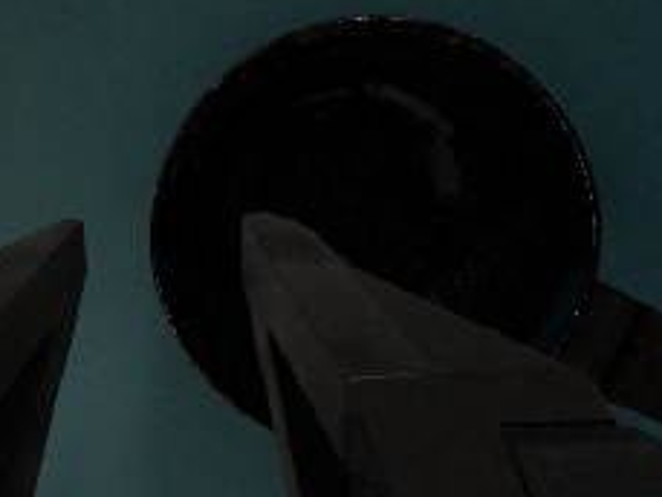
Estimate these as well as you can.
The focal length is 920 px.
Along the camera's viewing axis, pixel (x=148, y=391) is two hundred twenty-four millimetres out.
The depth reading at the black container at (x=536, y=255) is one hundred eighty-three millimetres.
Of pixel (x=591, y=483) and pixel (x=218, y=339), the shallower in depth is pixel (x=591, y=483).
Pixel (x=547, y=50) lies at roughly two hundred nineteen millimetres from the camera.
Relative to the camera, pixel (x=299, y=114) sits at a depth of one hundred ninety-four millimetres.
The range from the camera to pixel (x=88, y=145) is two hundred thirteen millimetres.
